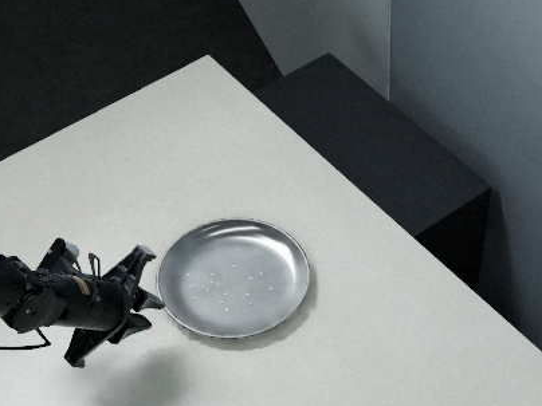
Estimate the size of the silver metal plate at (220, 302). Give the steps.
True size ≈ 19.9 cm
Opposite edges: (155, 278), (311, 278)
Apparent size = 311 - 155 = 156 px
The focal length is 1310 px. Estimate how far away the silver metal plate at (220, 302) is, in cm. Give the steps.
Depth = focal length * true size / apparent size = 1310 * 19.9 / 156 = 167.1 cm
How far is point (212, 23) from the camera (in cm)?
319.4
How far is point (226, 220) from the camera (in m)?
1.751
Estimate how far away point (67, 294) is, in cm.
142.9
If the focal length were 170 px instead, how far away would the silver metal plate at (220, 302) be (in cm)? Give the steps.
Depth = focal length * true size / apparent size = 170 * 19.9 / 156 = 21.7 cm
